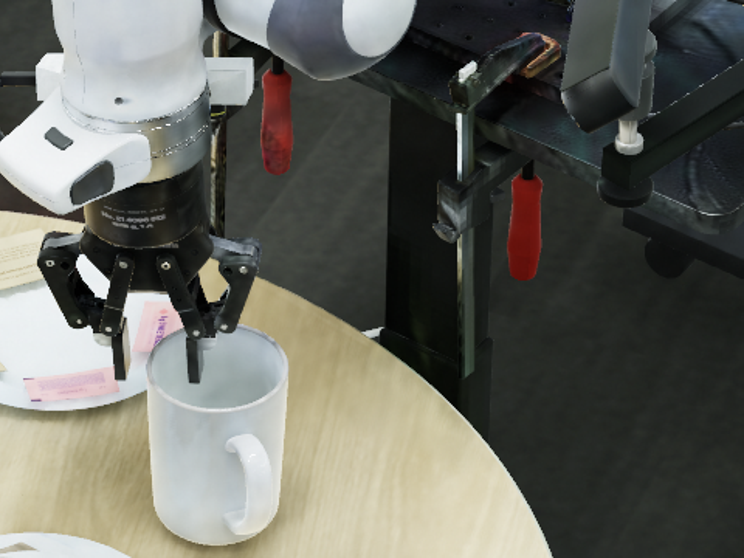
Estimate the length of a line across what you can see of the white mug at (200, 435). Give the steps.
Real size ≈ 8.5 cm
Opposite edges: (148, 438), (283, 432)
Apparent size = sqrt((283 - 148)^2 + (438 - 432)^2) = 135 px
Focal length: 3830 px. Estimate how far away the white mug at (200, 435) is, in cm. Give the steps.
Distance from the camera = focal length * real size / apparent size = 3830 * 8.5 / 135 = 241.1 cm
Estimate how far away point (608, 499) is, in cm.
357.3
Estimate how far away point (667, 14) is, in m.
2.629
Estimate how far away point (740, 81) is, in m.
2.230
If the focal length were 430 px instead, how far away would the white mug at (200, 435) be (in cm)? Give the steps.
Distance from the camera = focal length * real size / apparent size = 430 * 8.5 / 135 = 27.1 cm
